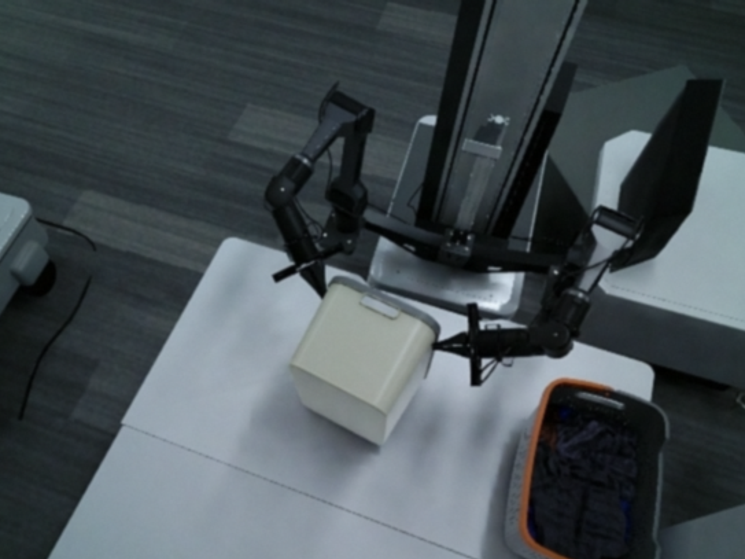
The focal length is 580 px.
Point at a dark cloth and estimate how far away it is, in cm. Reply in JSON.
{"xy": [576, 436], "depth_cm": 130.3}
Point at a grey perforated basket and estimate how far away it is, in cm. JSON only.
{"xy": [644, 558], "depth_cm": 111.5}
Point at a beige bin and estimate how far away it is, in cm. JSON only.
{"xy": [340, 346], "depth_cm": 112.4}
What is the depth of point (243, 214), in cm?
261.5
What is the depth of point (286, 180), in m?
1.181
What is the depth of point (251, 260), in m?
1.612
